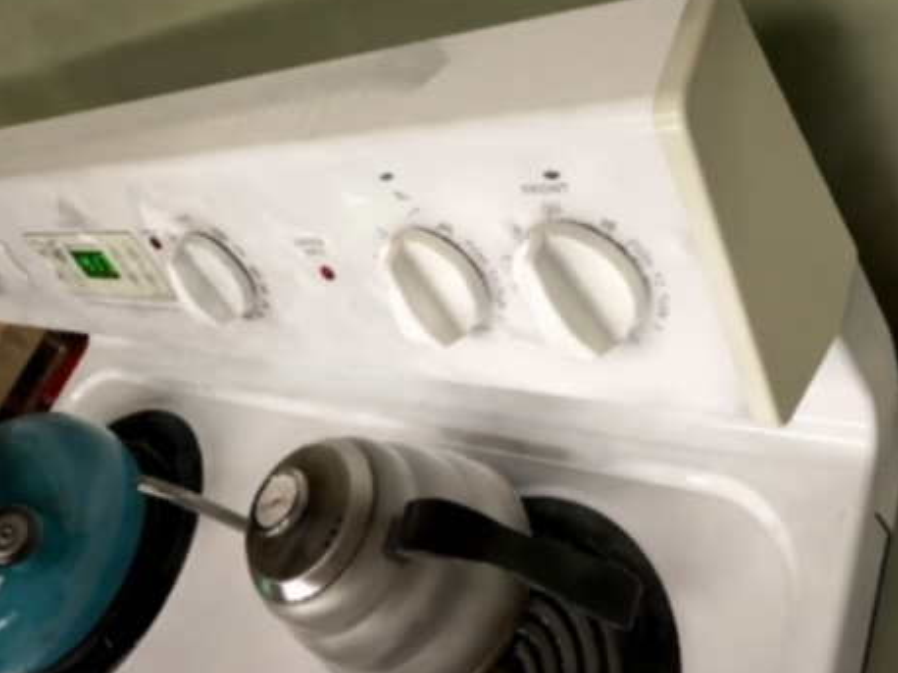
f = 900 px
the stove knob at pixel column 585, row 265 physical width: 38 mm.
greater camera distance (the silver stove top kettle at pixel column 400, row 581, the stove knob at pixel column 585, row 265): The silver stove top kettle.
